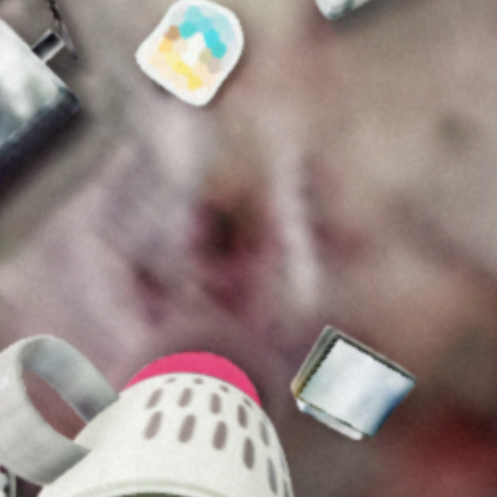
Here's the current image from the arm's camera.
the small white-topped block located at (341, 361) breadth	54 mm
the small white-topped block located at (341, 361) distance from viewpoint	197 mm
